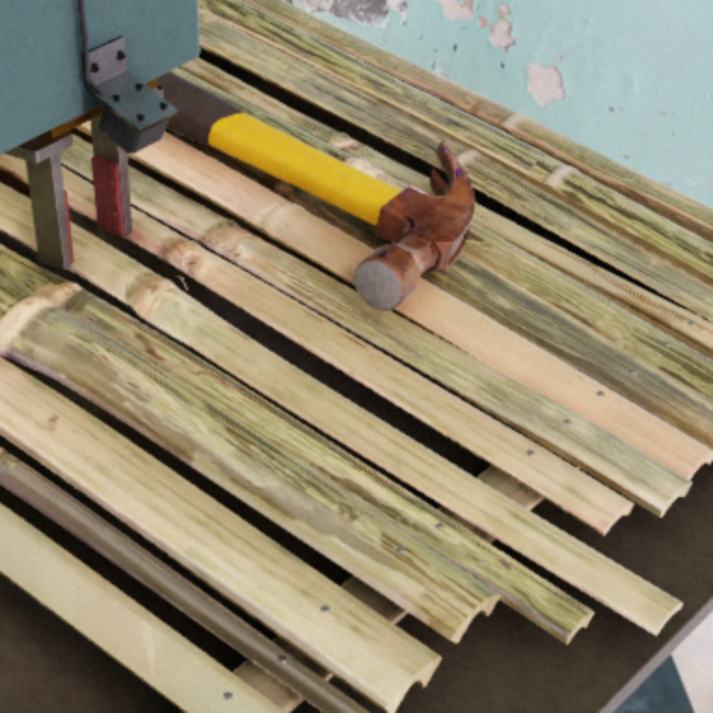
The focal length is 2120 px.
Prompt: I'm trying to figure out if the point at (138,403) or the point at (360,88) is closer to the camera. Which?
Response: The point at (138,403)

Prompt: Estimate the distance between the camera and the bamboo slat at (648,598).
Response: Around 92.7 centimeters

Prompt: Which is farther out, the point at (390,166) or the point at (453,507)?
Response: The point at (390,166)

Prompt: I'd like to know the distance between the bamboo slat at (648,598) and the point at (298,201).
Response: Around 31.2 centimeters

